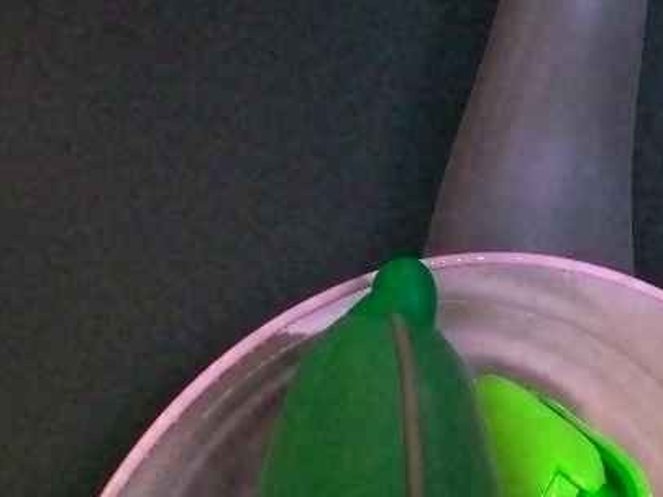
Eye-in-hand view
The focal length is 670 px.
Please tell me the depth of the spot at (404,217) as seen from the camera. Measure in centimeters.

11.7

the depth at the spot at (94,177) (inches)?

4.2

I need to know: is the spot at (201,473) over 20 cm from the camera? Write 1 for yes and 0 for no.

0

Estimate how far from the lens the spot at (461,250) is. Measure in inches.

3.6

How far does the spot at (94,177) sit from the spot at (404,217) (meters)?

0.051

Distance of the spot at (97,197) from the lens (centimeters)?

10.6

